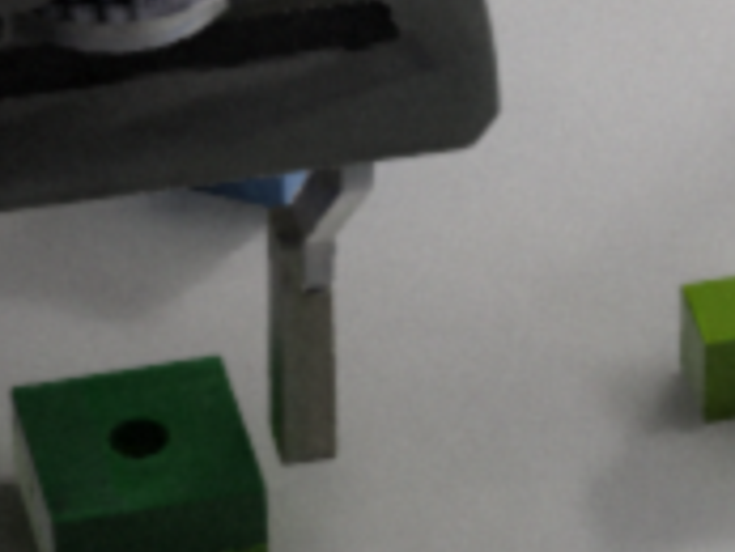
In camera coordinates, point (x=227, y=299) has a depth of 2.28 meters.
Measured from the camera, point (x=53, y=524) is 2.16 meters away.
The distance between the lens and the dark green square block at (x=99, y=494) is 2.17 meters.
The camera sees point (x=218, y=197) at a depth of 2.32 meters.
Taking depth into account, the dark green square block at (x=99, y=494) and point (x=91, y=150) are 0.11 meters apart.
The picture puts point (x=223, y=299) at a depth of 2.28 meters.
